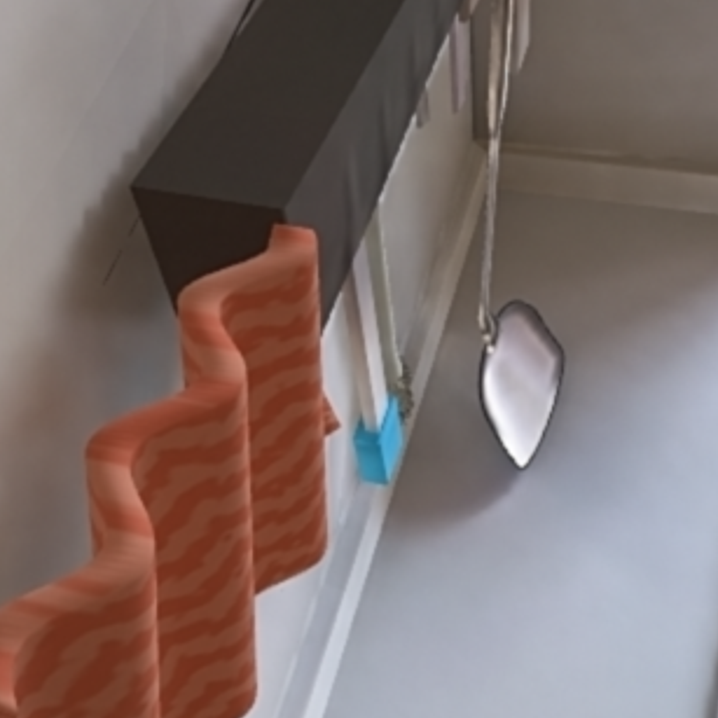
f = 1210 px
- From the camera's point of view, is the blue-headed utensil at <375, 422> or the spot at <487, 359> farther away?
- The spot at <487, 359>.
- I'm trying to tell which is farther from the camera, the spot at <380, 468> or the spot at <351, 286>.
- The spot at <380, 468>.
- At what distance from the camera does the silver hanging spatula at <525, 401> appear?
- 31.1 inches.
